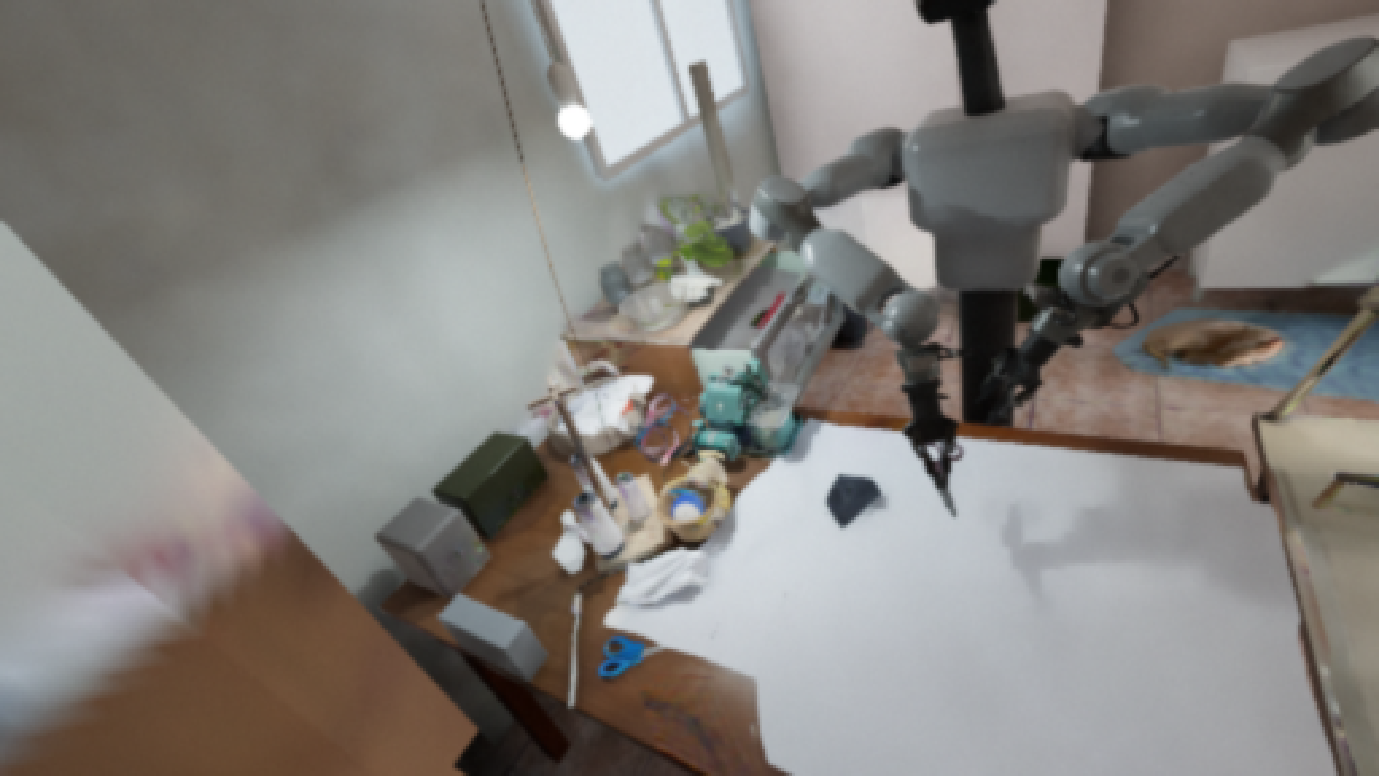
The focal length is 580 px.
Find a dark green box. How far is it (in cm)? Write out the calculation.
Pixel: (502, 470)
Edge pixels: (468, 455), (519, 506)
Span in pixels = sqrt((519 - 468)^2 + (506 - 455)^2) = 72 px
Real span ≈ 18.8 cm
Depth = focal length * real span / span in pixels = 580 * 18.8 / 72 = 151.4 cm
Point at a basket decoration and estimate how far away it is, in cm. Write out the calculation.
Pixel: (715, 489)
Edge pixels: (670, 528), (724, 474)
Span in pixels = sqrt((724 - 670)^2 + (528 - 474)^2) = 76 px
Real span ≈ 16.7 cm
Depth = focal length * real span / span in pixels = 580 * 16.7 / 76 = 127.4 cm
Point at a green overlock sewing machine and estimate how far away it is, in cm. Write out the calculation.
Pixel: (747, 418)
Edge pixels: (742, 371), (742, 457)
Span in pixels = 457 - 371 = 86 px
Real span ≈ 21.3 cm
Depth = focal length * real span / span in pixels = 580 * 21.3 / 86 = 143.7 cm
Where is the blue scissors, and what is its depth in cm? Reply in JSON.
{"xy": [634, 656], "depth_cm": 108.2}
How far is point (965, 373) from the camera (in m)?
1.526
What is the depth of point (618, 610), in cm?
118.4
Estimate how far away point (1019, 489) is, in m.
1.156
